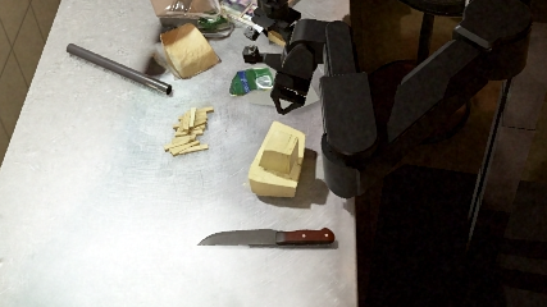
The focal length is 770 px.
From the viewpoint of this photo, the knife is 1.53 meters away.
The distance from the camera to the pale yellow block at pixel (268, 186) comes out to 1.59 meters.
